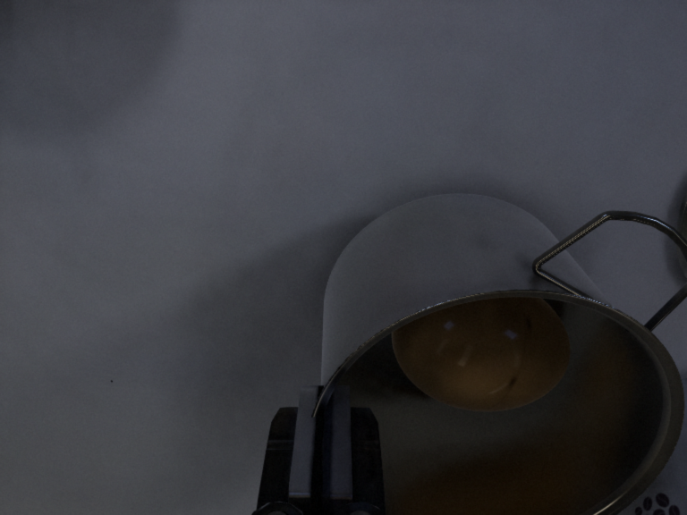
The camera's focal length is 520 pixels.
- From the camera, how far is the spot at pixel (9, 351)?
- The camera sees the spot at pixel (9, 351) at a depth of 22.2 cm.
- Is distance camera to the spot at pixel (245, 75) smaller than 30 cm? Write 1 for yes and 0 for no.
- 1
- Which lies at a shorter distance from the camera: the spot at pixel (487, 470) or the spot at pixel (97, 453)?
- From the camera's viewpoint, the closer of the spot at pixel (487, 470) and the spot at pixel (97, 453) is the spot at pixel (487, 470).
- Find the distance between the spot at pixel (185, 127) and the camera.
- The z-distance from the camera to the spot at pixel (185, 127) is 17.9 cm.
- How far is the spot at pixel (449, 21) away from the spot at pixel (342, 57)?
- The estimated distance from the spot at pixel (342, 57) to the spot at pixel (449, 21) is 3.5 cm.
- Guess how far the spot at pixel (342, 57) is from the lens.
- The distance between the lens and the spot at pixel (342, 57) is 16.9 cm.
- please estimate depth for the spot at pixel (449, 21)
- From where the picture was taken, the spot at pixel (449, 21) is about 16.5 cm away.
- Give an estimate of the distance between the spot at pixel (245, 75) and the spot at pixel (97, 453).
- The distance of the spot at pixel (245, 75) from the spot at pixel (97, 453) is about 19.2 cm.
